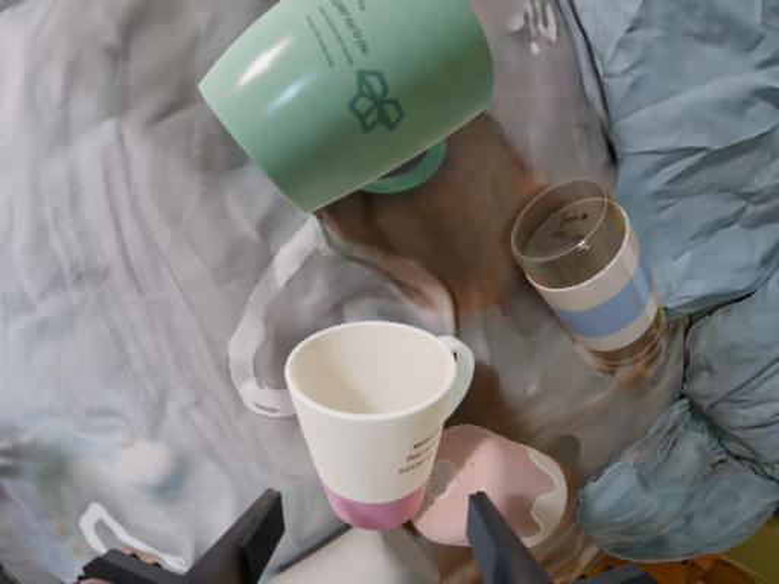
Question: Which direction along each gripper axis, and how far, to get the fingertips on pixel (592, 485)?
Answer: 24.9 cm to the right, 11.7 cm down, 20.9 cm forward

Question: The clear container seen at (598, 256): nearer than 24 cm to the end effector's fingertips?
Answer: yes

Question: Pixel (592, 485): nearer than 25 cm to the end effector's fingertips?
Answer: no

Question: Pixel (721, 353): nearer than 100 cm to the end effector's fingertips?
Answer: yes

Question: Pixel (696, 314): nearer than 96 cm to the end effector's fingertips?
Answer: yes

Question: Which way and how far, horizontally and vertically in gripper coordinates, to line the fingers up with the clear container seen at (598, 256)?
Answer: 11.5 cm to the right, 11.6 cm up

